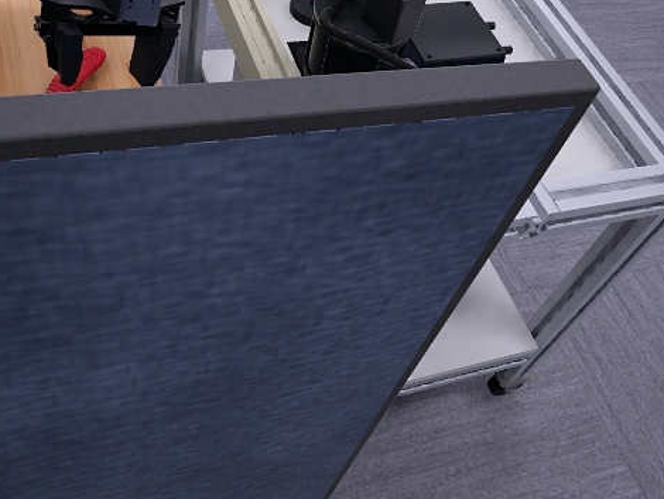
(1) Estimate how far the spot at (28, 118) lies from the spot at (216, 349) in the physical scene. No need to be exact. Write numbers in words.
Solution: twenty-two centimetres
(2) Say whether the spot at (386, 65) sits closer to the lens than the spot at (572, 31) does. True or false?
Solution: true
(3) Which one is farther, camera-wise: the spot at (507, 157) or the spot at (103, 496)?
Solution: the spot at (103, 496)
(4) How far is the spot at (386, 65) located from the spot at (103, 496)? No need to be exact. Write numbers in words.
Solution: forty-six centimetres
(5) Camera distance of the spot at (281, 424)? No need to be exact. Write numbers in words.
Solution: sixty-two centimetres
(6) How far away does the spot at (28, 118) sit from the point where this was shot? No need to be exact. Write numbers in words.
Solution: twenty-eight centimetres
(7) Is the spot at (216, 349) less than 80 centimetres out from the lens? True or false?
Solution: true
